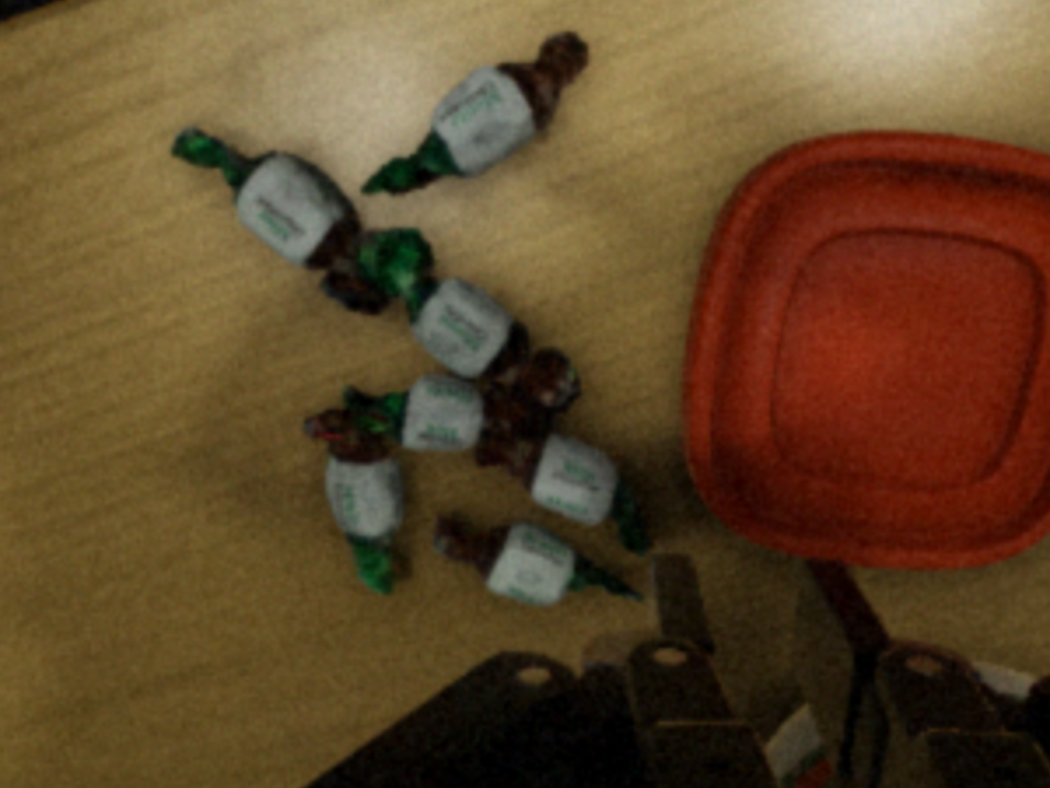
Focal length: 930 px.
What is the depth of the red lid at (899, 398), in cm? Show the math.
Actual span ≈ 11.1 cm
Endpoints: (871, 567), (944, 133)
Apparent span = √((944 − 871)² + (567 − 133)²) = 440 px
Depth = focal length × actual span ÷ apparent span = 930 × 11.1 ÷ 440 = 23.5 cm
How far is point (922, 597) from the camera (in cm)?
27.5
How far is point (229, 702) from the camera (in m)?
0.29
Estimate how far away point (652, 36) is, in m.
0.23
